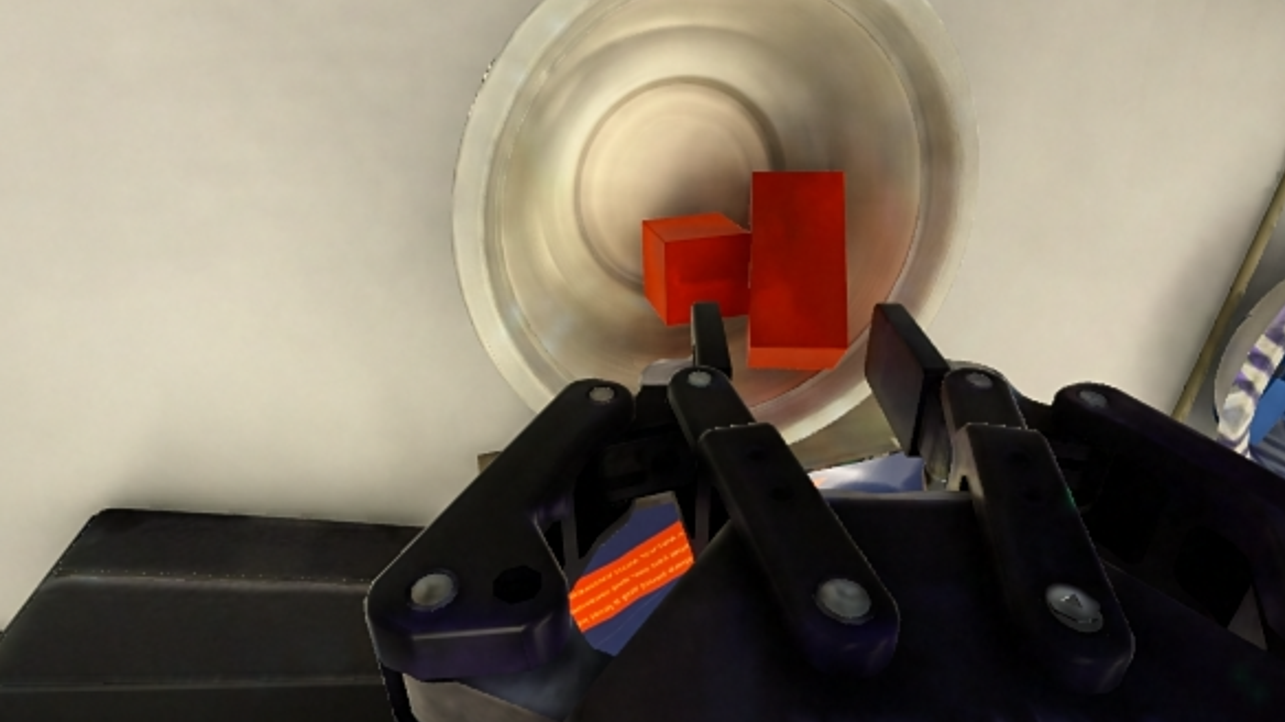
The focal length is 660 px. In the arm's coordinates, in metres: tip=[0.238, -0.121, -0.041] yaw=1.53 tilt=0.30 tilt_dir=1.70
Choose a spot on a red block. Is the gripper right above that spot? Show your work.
Red block: pixel (808, 221)
Going straight down, the gripper lands at: (723, 274)
Gap right in the image ≈ 0.025 m
Gap up in the image ≈ 0.018 m
Image right, in the arm's axes = (cos(yaw), sin(yaw)) = (cos(1.53), sin(1.53)) = (0.041, 0.999)
Image up, in the arm's axes = (-sin(yaw), cos(yaw)) = (-0.999, 0.041)
Move = gap right × image right + gap up × image up = 0.025 × (0.041, 0.999) + 0.018 × (-0.999, 0.041) = (-0.017, 0.026) m
Target = tip + move = (0.238, -0.121) + (-0.017, 0.026) = (0.221, -0.095) m
Distance to move = √((-0.017)² + 0.026²) = 0.031 m
Lined up (within 0.02 m)? 0.031 ≥ 0.02, so no
